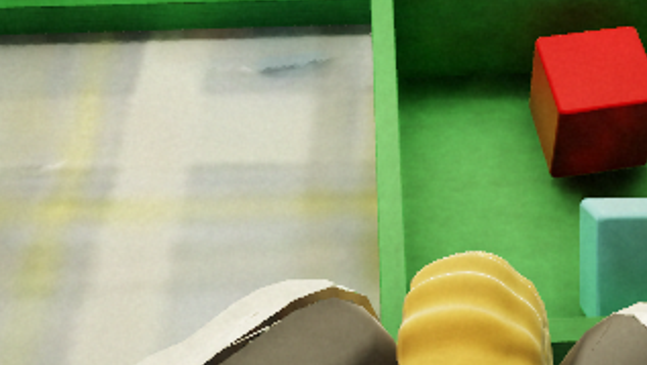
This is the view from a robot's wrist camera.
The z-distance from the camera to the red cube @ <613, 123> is 265 mm.
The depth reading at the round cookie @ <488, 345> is 93 mm.
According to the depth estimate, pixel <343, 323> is 95 mm from the camera.
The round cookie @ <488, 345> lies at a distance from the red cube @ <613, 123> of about 185 mm.
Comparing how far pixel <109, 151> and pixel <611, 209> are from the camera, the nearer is pixel <611, 209>.
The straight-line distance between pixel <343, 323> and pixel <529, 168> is 200 mm.
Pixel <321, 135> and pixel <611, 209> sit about 101 mm from each other.
